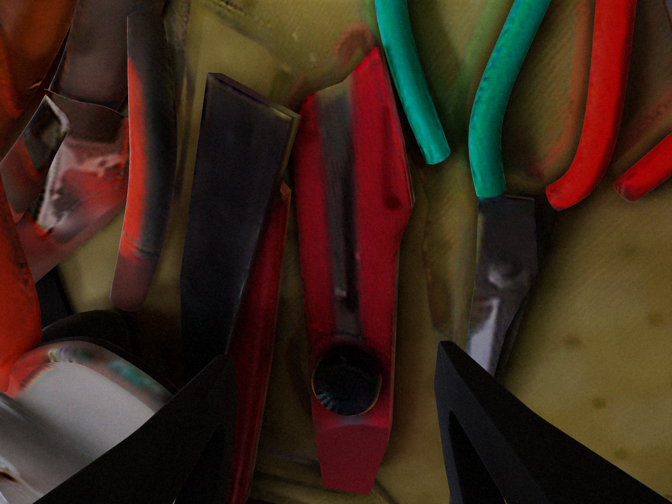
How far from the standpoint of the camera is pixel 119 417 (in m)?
0.143

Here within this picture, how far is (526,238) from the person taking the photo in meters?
0.149

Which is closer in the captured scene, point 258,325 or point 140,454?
point 140,454

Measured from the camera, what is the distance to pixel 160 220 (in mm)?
153

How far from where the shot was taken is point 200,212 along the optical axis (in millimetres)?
155

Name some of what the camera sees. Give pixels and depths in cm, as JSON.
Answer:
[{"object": "red utility knife", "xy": [349, 387], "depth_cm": 16.6}, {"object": "orange pliers", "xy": [145, 148], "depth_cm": 14.2}]

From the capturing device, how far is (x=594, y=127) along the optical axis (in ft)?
0.445

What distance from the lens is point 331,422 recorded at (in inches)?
7.22

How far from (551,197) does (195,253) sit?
0.112 metres

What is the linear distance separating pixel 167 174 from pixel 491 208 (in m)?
0.099

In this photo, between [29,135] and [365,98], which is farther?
[29,135]

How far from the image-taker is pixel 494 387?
0.083 m

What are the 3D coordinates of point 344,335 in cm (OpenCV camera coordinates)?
(0.3, 2.9, 17.0)

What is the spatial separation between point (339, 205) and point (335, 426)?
8.5 cm

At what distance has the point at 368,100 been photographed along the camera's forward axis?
0.469 ft

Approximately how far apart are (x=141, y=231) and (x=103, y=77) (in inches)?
1.99

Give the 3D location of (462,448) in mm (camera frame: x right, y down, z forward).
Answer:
(25, 39, 96)
